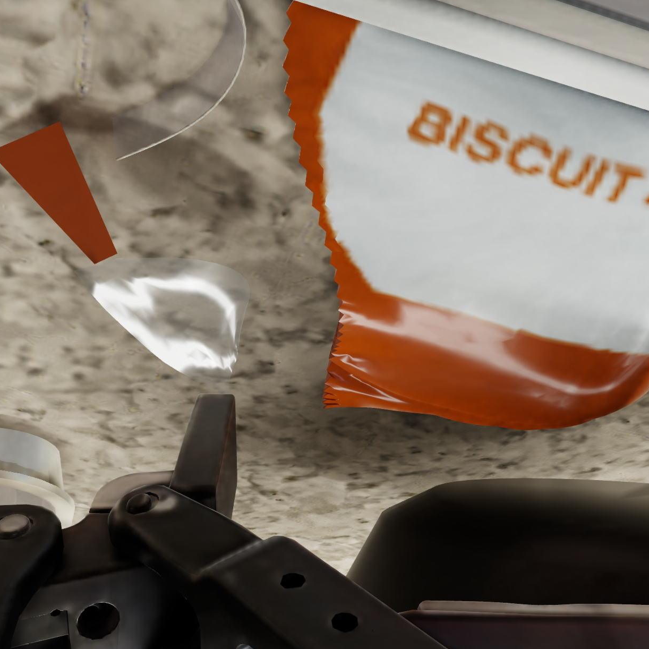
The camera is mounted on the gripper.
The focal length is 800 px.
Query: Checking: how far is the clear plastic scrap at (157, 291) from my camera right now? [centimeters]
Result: Approximately 18.2 cm
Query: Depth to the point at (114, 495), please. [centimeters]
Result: Approximately 12.3 cm
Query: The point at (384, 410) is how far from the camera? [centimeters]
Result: Approximately 29.5 cm
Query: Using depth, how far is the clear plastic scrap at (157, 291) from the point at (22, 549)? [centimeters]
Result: Approximately 8.8 cm
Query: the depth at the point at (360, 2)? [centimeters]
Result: Approximately 10.7 cm
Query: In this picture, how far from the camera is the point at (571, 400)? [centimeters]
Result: Approximately 16.9 cm
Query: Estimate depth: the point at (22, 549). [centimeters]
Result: Approximately 10.1 cm
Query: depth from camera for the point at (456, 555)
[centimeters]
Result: Approximately 21.5 cm
